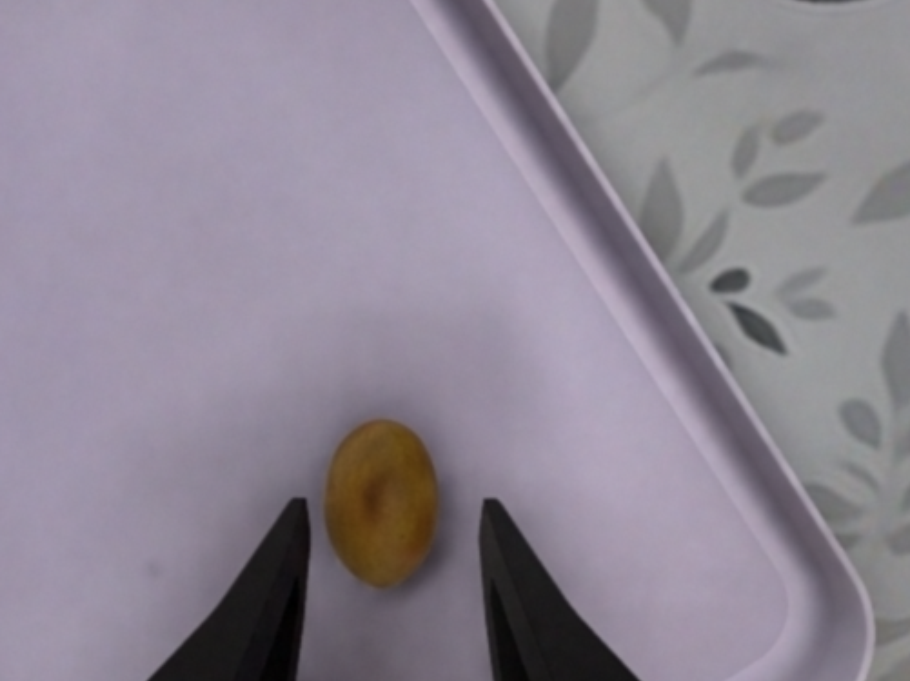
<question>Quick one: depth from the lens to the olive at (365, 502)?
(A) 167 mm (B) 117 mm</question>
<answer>(B) 117 mm</answer>
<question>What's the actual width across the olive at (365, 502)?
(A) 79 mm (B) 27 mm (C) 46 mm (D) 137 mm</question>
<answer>(B) 27 mm</answer>
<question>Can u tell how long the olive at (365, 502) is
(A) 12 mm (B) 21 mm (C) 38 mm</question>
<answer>(C) 38 mm</answer>
